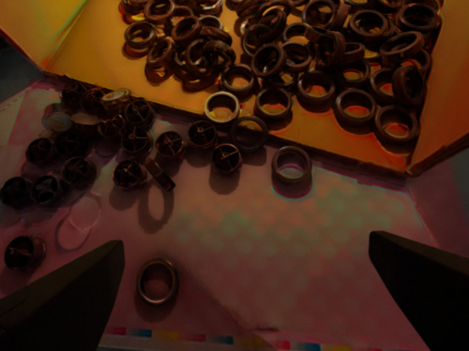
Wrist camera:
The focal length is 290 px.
[request] In the real world, how wide is the loose ring at (x=175, y=286), in inches? Digits only.
[reply] 1.3
[request] Could you figure out which of the black hub at (x=16, y=199) and the loose ring at (x=175, y=286) is farther away?
[reply] black hub
